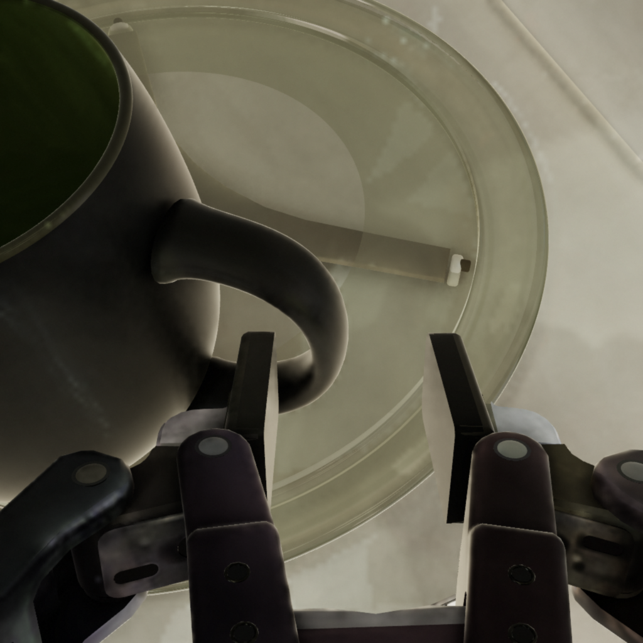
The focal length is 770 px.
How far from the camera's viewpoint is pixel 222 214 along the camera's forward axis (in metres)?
0.16

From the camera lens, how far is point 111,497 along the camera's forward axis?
11.3 centimetres

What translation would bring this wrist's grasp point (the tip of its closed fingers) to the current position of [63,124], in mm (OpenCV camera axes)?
(-81, -67, 52)

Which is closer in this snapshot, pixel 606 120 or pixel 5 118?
pixel 5 118

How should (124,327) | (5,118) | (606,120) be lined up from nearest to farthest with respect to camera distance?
(124,327)
(5,118)
(606,120)

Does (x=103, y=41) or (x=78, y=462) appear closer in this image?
(x=78, y=462)

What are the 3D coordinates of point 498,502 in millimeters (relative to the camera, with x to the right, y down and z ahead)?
(26, 26, 112)

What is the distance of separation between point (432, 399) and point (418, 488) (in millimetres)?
79

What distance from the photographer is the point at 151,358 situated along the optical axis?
6.83 inches

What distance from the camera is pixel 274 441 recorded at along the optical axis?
15.7 centimetres

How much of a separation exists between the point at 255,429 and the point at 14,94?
13.5 centimetres

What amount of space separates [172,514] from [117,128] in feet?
0.25

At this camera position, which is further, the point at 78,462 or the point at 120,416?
the point at 120,416

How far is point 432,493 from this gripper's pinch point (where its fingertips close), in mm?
74

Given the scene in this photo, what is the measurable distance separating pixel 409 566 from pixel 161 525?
0.375 ft

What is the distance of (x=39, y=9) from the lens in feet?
0.58

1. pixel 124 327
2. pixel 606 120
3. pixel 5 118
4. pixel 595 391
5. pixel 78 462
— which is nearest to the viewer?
pixel 78 462

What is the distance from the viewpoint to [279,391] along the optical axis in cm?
20.2

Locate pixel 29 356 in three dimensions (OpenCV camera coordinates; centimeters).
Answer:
(-5.7, 0.7, 14.9)

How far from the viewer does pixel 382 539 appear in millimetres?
218

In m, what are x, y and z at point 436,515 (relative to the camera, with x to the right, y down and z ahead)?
(0.033, 0.056, 0.222)

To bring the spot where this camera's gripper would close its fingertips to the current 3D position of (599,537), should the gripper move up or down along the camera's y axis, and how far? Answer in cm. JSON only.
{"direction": "down", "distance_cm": 2.3}

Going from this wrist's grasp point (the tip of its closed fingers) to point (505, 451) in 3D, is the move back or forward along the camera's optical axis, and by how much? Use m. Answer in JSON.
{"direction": "back", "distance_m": 0.047}

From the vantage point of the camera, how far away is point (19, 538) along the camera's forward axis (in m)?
0.10

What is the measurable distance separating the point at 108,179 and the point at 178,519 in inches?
2.63

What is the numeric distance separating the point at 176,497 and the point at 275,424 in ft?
0.15

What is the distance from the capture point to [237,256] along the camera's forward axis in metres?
0.16
